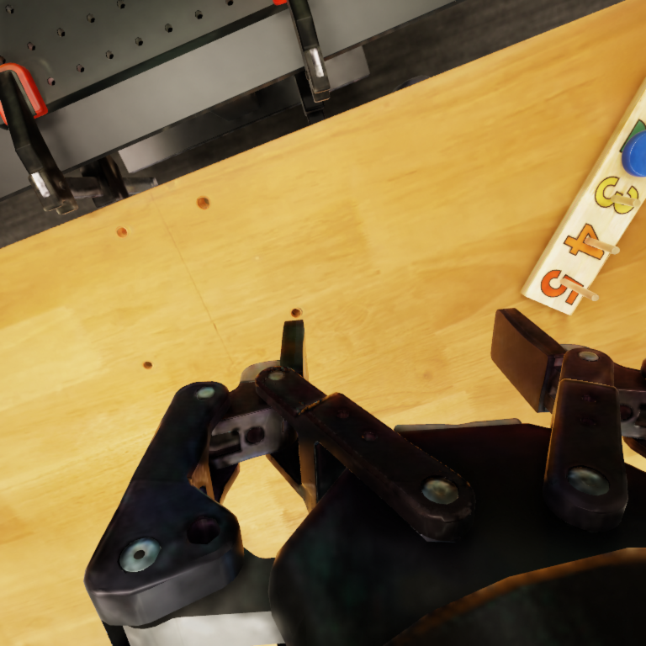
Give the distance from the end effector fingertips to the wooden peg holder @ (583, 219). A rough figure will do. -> Approximately 32cm.
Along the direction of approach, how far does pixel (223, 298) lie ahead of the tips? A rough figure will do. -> It's 24cm.
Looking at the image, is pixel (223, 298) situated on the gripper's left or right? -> Pretty sure it's left.
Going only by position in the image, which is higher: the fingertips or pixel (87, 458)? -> The fingertips are higher in the image.
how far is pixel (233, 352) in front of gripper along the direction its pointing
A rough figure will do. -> 24cm.
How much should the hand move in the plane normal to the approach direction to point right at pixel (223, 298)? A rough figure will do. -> Shift 11cm to the left and 8cm down.
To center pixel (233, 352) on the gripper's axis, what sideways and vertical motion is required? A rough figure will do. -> It's 11cm to the left and 13cm down.
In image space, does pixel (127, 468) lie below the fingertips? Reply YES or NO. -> YES.
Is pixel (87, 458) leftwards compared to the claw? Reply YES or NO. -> YES
